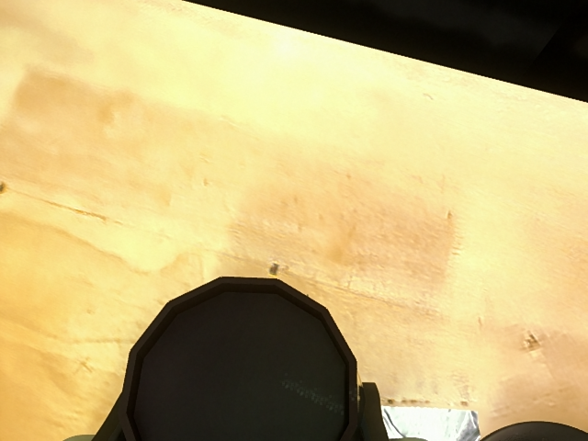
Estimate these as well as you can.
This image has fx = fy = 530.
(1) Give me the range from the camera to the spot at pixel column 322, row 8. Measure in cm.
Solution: 69.4 cm
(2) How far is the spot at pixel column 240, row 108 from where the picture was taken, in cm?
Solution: 31.2 cm
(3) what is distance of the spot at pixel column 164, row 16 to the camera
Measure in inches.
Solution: 13.0 in
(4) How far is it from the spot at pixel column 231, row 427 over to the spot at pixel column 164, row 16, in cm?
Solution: 27.3 cm
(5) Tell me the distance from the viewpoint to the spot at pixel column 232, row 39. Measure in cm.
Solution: 32.6 cm
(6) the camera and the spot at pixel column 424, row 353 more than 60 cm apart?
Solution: no
